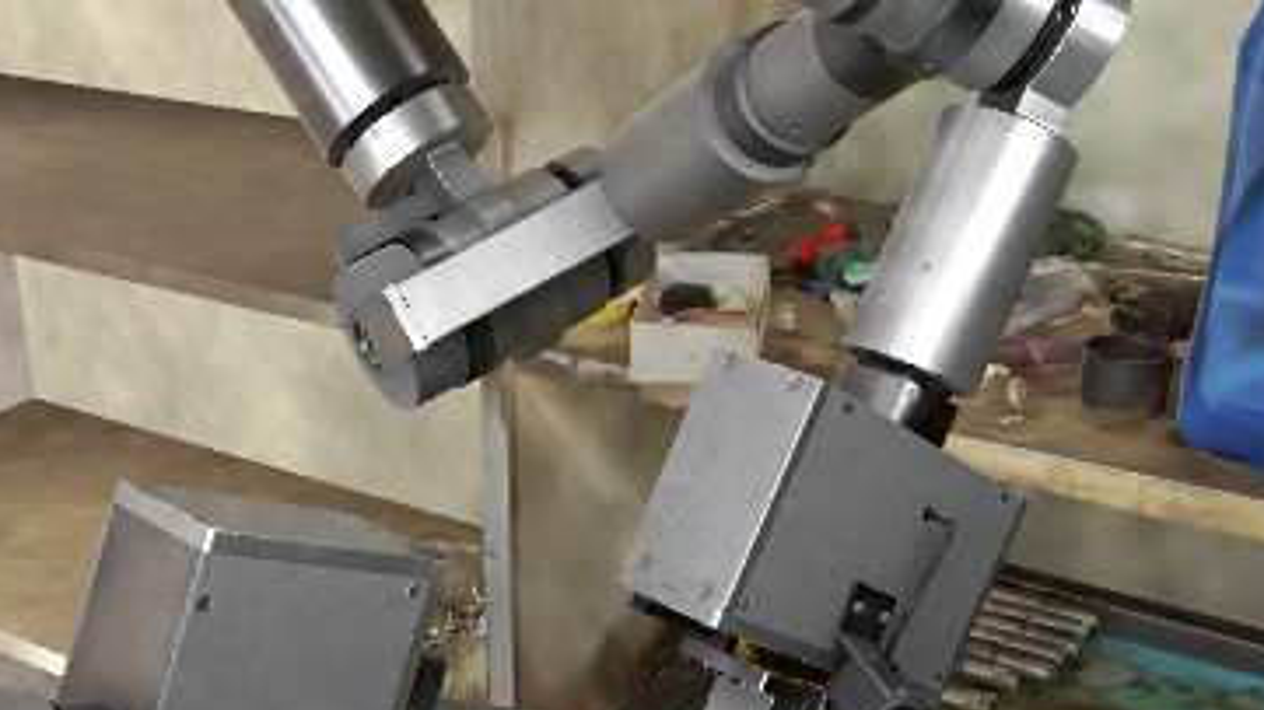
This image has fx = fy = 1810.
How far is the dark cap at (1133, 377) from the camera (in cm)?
103.4
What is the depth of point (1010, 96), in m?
0.60
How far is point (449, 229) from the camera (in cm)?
84.7
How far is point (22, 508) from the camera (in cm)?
202.7
